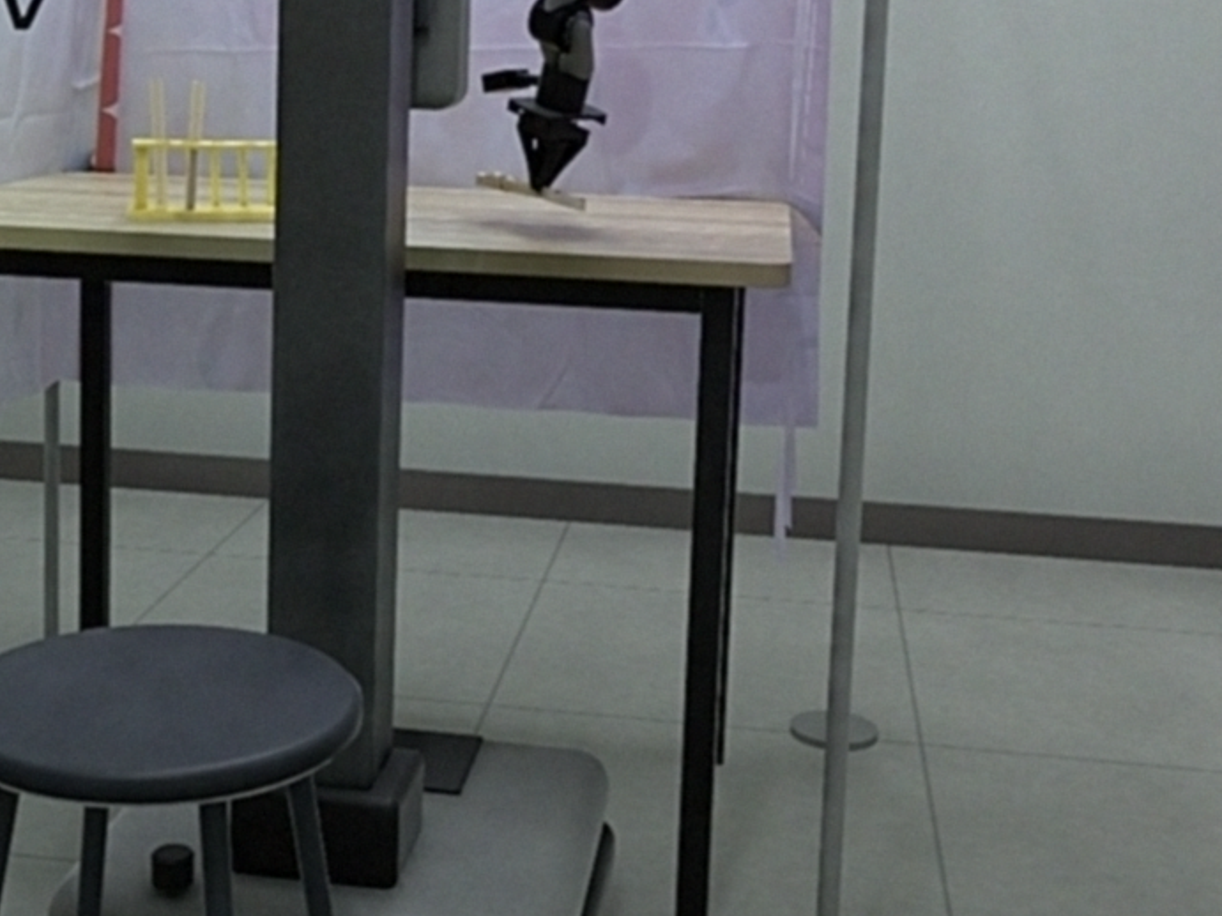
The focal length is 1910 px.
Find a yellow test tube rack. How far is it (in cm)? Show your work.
Location: (253, 211)
Edges: (201, 218), (202, 141)
Size in pixels = sqrt((202 - 201)^2 + (218 - 141)^2) = 77 px
Physical size: about 8.7 cm
Depth = focal length * physical size / size in pixels = 1910 * 8.7 / 77 = 215.8 cm
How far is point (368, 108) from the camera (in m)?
1.66
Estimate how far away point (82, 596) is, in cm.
265.0
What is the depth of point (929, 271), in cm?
351.7
